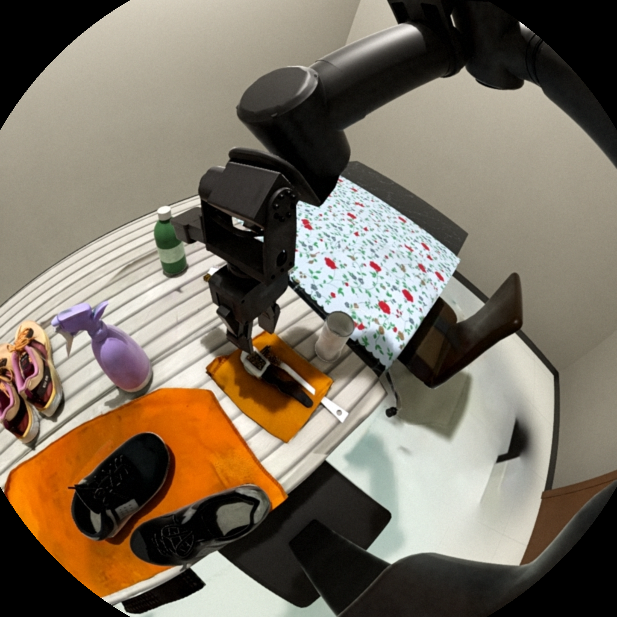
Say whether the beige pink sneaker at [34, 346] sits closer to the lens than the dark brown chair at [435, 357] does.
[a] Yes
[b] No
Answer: a
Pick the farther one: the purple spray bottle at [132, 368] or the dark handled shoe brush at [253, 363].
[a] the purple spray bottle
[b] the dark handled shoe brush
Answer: b
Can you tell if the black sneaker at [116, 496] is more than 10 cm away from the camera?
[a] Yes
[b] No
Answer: a
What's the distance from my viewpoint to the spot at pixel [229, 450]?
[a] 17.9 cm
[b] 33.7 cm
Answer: b
